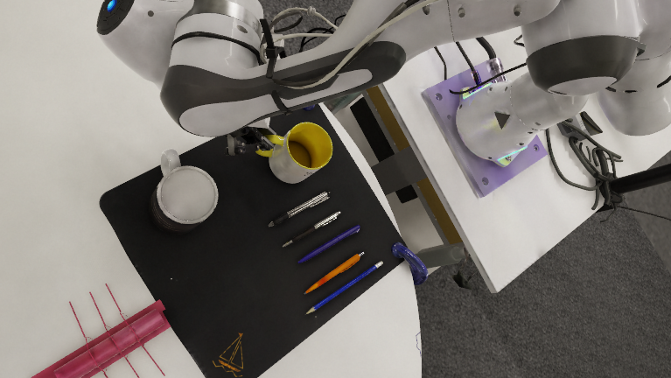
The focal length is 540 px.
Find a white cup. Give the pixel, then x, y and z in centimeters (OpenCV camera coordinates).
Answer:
(293, 161), at (-6.8, -4.5, 86.4)

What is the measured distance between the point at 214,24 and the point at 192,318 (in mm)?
475

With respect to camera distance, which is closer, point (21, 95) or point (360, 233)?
point (21, 95)

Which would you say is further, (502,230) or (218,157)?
(502,230)

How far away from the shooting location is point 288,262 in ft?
3.03

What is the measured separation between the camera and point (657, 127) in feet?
2.63

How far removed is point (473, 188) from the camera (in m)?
1.11

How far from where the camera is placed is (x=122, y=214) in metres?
0.83

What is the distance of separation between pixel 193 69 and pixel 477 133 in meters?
0.68

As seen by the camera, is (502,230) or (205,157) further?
(502,230)

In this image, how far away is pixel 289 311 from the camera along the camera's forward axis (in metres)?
0.90

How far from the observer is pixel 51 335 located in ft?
2.47

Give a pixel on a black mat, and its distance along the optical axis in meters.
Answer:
(218,283), 0.865 meters

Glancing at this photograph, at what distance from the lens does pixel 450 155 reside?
110.6 centimetres

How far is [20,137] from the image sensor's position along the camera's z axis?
0.79 metres

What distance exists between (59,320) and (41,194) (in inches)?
7.26

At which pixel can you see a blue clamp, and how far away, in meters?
[417, 272], 1.028 meters

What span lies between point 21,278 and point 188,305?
234mm

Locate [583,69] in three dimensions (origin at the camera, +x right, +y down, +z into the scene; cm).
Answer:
(24.8, -11.9, 53.4)

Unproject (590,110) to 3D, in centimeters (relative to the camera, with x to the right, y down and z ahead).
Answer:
(63.4, -19.5, 133.5)
